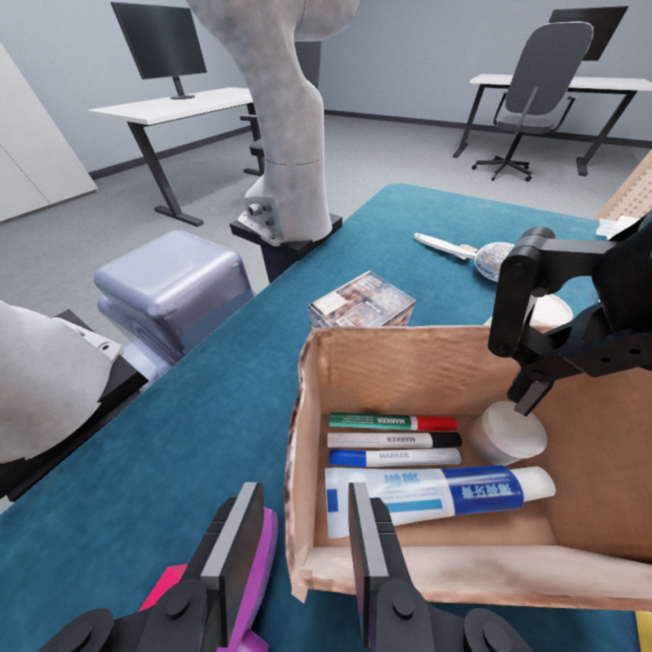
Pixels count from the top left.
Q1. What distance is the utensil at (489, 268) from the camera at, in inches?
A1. approx. 17 in

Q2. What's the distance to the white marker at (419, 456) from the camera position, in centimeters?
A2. approx. 25 cm

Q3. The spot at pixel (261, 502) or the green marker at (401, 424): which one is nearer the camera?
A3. the spot at pixel (261, 502)

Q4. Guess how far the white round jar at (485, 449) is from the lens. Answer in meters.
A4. approx. 0.25 m

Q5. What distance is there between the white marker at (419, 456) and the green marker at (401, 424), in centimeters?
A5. approx. 3 cm

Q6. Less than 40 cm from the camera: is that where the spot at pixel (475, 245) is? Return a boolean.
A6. false

